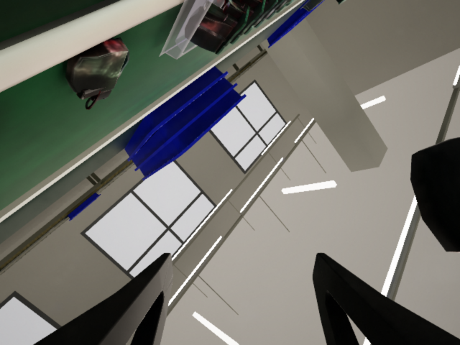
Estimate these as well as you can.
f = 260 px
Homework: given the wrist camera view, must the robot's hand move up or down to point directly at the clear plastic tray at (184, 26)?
up
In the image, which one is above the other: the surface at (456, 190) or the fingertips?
the surface at (456, 190)
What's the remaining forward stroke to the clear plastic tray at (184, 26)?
0.220 m
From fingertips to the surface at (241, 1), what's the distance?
0.276 m
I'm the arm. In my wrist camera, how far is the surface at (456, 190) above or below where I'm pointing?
up 0.034 m
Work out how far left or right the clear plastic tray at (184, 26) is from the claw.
left 0.057 m
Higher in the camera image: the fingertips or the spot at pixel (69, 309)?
the fingertips
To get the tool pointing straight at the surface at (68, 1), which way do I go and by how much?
left 0.098 m, then up 0.109 m
